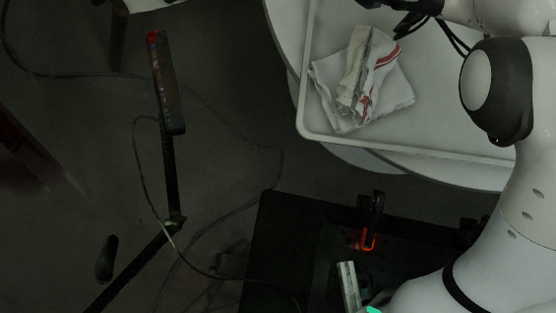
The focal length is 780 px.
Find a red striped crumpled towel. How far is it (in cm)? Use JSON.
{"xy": [352, 98], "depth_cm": 140.9}
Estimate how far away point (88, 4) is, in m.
2.272
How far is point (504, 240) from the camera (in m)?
0.874
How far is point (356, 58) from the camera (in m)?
1.380
